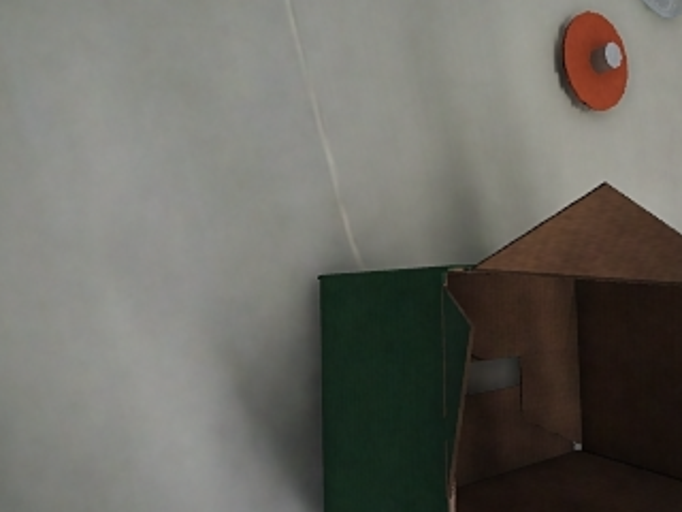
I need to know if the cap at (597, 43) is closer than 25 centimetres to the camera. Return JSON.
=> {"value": false}
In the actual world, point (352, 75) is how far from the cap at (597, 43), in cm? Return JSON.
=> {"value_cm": 20.9}
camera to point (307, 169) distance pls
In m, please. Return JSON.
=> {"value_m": 0.321}
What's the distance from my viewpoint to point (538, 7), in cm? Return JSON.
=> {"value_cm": 39.6}
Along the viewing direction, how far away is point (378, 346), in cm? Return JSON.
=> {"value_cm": 25.0}
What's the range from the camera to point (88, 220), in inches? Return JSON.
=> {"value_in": 11.0}
